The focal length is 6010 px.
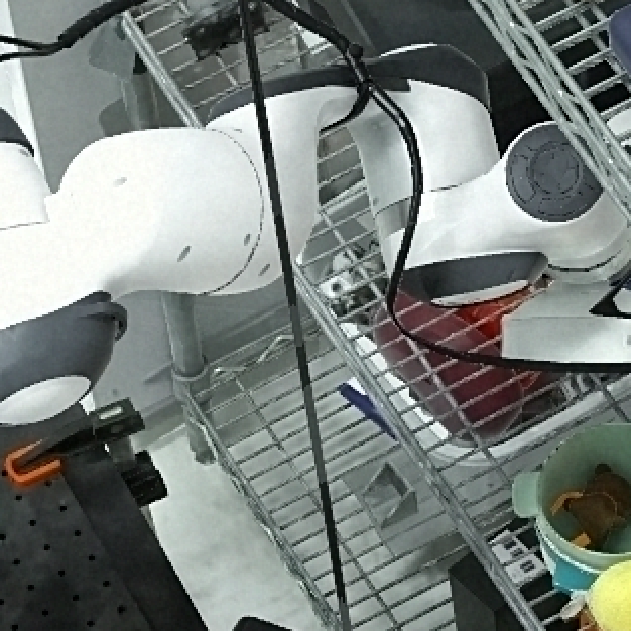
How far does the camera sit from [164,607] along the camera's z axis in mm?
4494

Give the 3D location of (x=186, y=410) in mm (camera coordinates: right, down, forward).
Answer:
(-116, 85, 5402)

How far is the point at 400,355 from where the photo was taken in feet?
16.76

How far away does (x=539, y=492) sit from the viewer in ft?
14.68

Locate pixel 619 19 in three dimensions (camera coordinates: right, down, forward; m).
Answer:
(0.187, -0.182, 3.704)

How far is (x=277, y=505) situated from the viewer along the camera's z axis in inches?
214.45

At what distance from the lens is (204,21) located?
187.98 inches

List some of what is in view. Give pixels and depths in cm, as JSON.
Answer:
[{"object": "brown plush toy", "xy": [607, 509], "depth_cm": 448.1}]

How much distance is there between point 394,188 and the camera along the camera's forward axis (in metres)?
4.16

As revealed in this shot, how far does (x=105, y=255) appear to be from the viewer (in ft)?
12.82

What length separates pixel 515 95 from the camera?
4.45 meters

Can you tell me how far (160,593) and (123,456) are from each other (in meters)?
0.14
